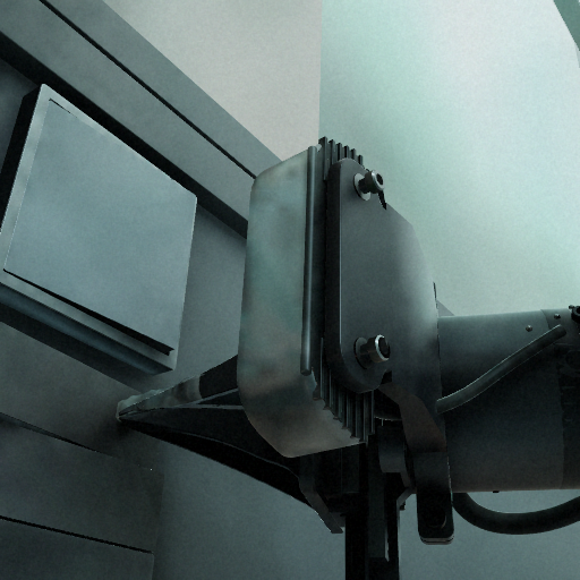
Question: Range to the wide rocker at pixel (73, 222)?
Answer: 274mm

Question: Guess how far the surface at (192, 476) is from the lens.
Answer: 306mm

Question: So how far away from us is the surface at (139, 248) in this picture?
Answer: 296mm

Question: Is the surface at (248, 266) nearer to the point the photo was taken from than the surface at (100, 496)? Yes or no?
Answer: yes

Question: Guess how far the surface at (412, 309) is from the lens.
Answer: 189mm

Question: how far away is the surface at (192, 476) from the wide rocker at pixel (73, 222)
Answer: 112mm

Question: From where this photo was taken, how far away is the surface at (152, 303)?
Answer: 292mm

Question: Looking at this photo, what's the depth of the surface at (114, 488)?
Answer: 258mm

